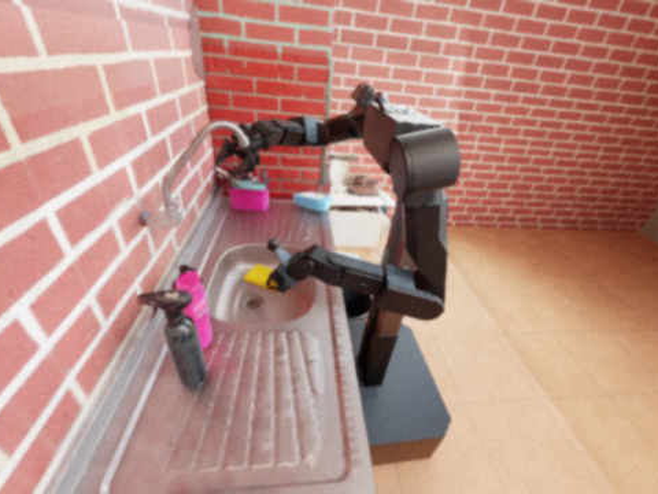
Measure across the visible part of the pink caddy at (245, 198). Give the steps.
Real size: about 16.7 cm
Edges: (230, 198), (268, 198)
Size in the image = 268 - 230 = 38 px
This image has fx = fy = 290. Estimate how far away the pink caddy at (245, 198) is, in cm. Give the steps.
Depth = focal length * real size / size in the image = 290 * 16.7 / 38 = 127.4 cm
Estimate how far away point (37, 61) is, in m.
0.41
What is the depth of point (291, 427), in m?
0.60
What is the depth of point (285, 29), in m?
1.10
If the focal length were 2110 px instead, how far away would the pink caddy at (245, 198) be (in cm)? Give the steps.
Depth = focal length * real size / size in the image = 2110 * 16.7 / 38 = 927.3 cm
